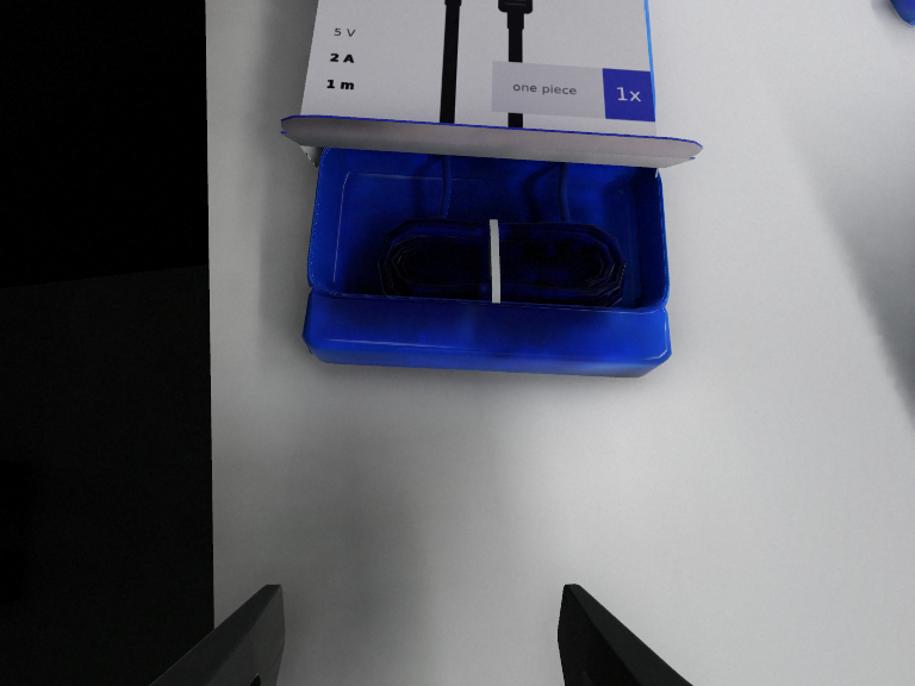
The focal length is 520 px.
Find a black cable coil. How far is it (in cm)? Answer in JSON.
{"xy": [424, 249], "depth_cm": 14.6}
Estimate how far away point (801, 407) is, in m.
0.150
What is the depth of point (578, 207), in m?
0.162
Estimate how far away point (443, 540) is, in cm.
13.4
